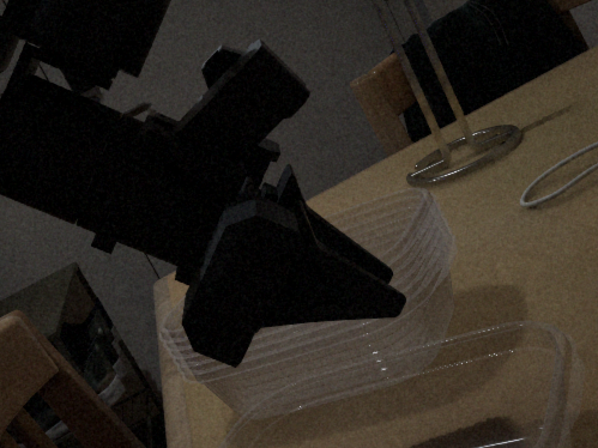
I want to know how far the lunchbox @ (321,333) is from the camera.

59.1 cm

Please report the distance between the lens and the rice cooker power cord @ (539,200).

79.0 cm

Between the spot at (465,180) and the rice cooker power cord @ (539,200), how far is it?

18.4 cm

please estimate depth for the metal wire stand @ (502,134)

102.8 cm

